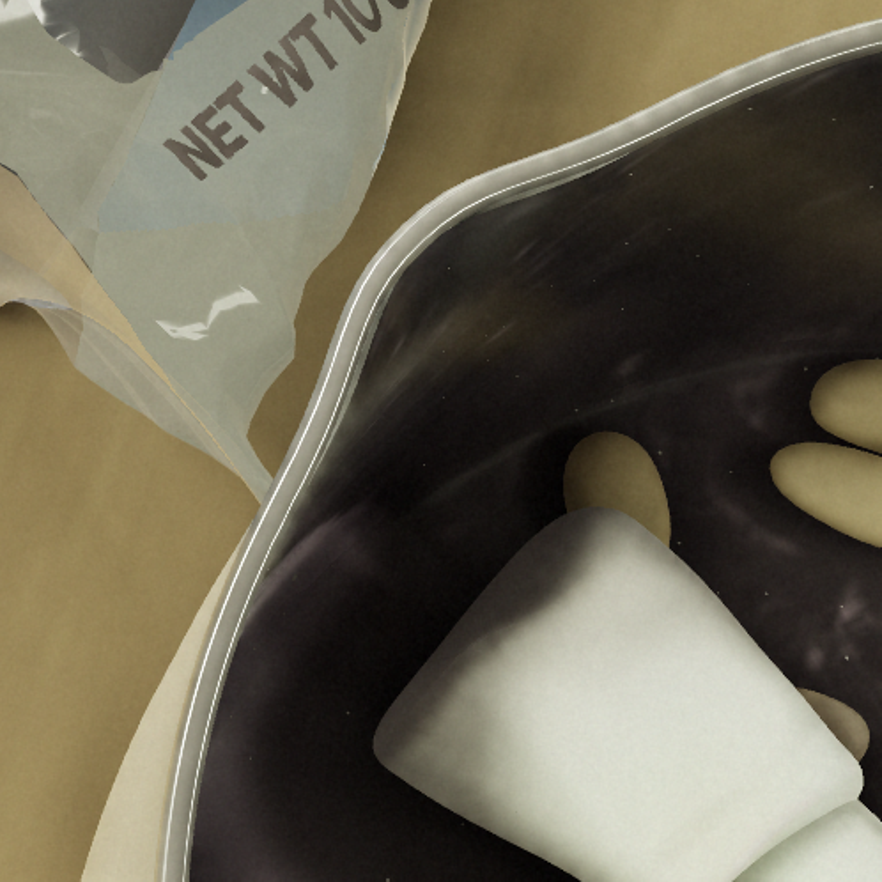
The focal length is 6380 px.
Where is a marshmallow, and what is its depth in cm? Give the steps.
Pixel: (595, 688)
Endpoints: (531, 852), (736, 618)
Apparent size = √((736 − 531)² + (852 − 618)²) = 311 px
Physical size ≈ 2.6 cm
Depth = focal length × physical size / apparent size = 6380 × 2.6 / 311 = 53.3 cm
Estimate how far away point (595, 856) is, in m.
0.533
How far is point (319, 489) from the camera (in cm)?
52.5
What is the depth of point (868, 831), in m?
0.540
